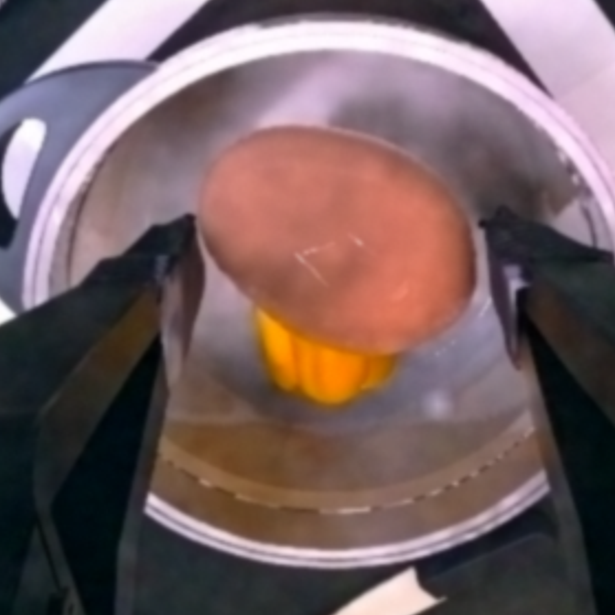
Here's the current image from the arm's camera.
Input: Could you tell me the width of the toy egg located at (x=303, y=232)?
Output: 5.3 cm
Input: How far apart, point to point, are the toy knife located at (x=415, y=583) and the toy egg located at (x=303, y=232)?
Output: 20.4 cm
